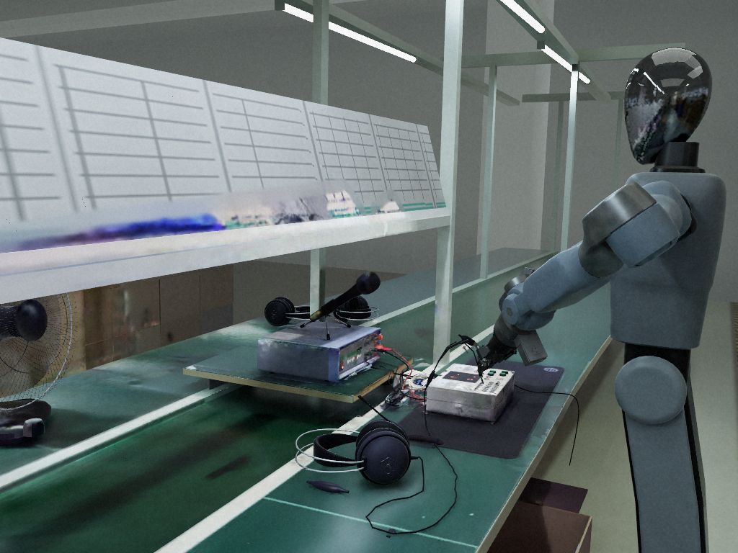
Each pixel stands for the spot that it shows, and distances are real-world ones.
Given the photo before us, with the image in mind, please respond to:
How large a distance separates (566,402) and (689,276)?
0.534 m

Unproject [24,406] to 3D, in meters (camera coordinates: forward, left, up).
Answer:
(1.583, 0.783, -0.296)

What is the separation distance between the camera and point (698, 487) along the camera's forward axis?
149.7cm

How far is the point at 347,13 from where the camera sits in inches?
109.68

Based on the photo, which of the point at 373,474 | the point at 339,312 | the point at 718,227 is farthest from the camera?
the point at 339,312

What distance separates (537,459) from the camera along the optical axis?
148.0 centimetres

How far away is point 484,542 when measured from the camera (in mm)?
1119

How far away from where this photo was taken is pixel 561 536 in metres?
1.416

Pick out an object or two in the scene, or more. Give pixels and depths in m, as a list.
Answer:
- power supply [312,356]: 1.700 m
- black headset cable [393,531]: 1.130 m
- dark headset [382,435]: 1.284 m
- black microphone [370,285]: 1.759 m

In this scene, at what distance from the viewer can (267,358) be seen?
175.3 cm

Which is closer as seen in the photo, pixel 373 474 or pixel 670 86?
pixel 373 474

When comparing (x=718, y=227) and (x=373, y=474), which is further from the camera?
(x=718, y=227)

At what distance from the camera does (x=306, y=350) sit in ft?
5.592

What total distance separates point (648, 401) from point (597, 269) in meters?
0.506

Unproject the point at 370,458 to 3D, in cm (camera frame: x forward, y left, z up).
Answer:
(126.5, -0.2, -33.1)

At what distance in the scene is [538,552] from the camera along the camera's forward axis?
1442 mm

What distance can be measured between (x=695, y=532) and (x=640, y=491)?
133 millimetres

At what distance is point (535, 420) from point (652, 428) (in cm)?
27.2
